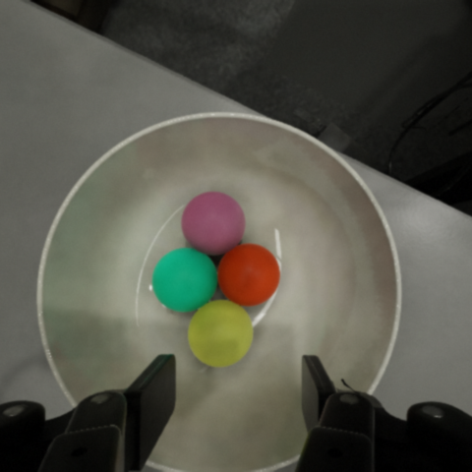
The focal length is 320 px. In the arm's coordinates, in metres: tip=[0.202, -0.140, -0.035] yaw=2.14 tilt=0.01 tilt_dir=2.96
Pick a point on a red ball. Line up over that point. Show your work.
Red ball: pixel (242, 272)
Going straight down, the gripper lands at: (244, 338)
Gap right in the image: about -0.001 m
Gap up in the image: about 0.039 m
Image right, in the arm's axes = (cos(yaw), sin(yaw)) = (cos(2.14), sin(2.14)) = (-0.539, 0.842)
Image up, in the arm's axes = (-sin(yaw), cos(yaw)) = (-0.842, -0.539)
Move = gap right * image right + gap up * image up = -0.001 * (-0.539, 0.842) + 0.039 * (-0.842, -0.539) = (-0.032, -0.022) m
Target = tip + move = (0.202, -0.140) + (-0.032, -0.022) = (0.170, -0.162) m
Length of the move = sqrt((-0.032)^2 + (-0.022)^2) = 0.039 m
Lined up to begin with (within 0.02 m)? 0.039 >= 0.02, so no
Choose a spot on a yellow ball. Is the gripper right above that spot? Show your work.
Yellow ball: pixel (227, 345)
Going straight down, the gripper lands at: (244, 338)
Gap right in the image: about -0.010 m
Gap up in the image: about -0.002 m
Image right, in the arm's axes = (cos(yaw), sin(yaw)) = (cos(2.14), sin(2.14)) = (-0.539, 0.842)
Image up, in the arm's axes = (-sin(yaw), cos(yaw)) = (-0.842, -0.539)
Move = gap right * image right + gap up * image up = -0.010 * (-0.539, 0.842) + (-0.002) * (-0.842, -0.539) = (0.007, -0.007) m
Target = tip + move = (0.202, -0.140) + (0.007, -0.007) = (0.209, -0.147) m
Length of the move = sqrt(0.007^2 + (-0.007)^2) = 0.010 m
Lined up (within 0.02 m)? 0.010 < 0.02, so yes
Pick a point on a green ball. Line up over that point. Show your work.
Green ball: pixel (173, 273)
Going straight down, the gripper lands at: (244, 338)
Gap right in the image: about -0.041 m
Gap up in the image: about 0.038 m
Image right, in the arm's axes = (cos(yaw), sin(yaw)) = (cos(2.14), sin(2.14)) = (-0.539, 0.842)
Image up, in the arm's axes = (-sin(yaw), cos(yaw)) = (-0.842, -0.539)
Move = gap right * image right + gap up * image up = -0.041 * (-0.539, 0.842) + 0.038 * (-0.842, -0.539) = (-0.010, -0.055) m
Target = tip + move = (0.202, -0.140) + (-0.010, -0.055) = (0.192, -0.195) m
Length of the move = sqrt((-0.010)^2 + (-0.055)^2) = 0.056 m
Lined up to begin with (within 0.02 m)? 0.056 >= 0.02, so no
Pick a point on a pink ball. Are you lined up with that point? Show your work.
Pink ball: pixel (210, 215)
Going straight down, the gripper lands at: (244, 338)
Gap right in the image: about -0.019 m
Gap up in the image: about 0.072 m
Image right, in the arm's axes = (cos(yaw), sin(yaw)) = (cos(2.14), sin(2.14)) = (-0.539, 0.842)
Image up, in the arm's axes = (-sin(yaw), cos(yaw)) = (-0.842, -0.539)
Move = gap right * image right + gap up * image up = -0.019 * (-0.539, 0.842) + 0.072 * (-0.842, -0.539) = (-0.050, -0.055) m
Target = tip + move = (0.202, -0.140) + (-0.050, -0.055) = (0.152, -0.195) m
Length of the move = sqrt((-0.050)^2 + (-0.055)^2) = 0.074 m
Lined up (within 0.02 m)? 0.074 >= 0.02, so no
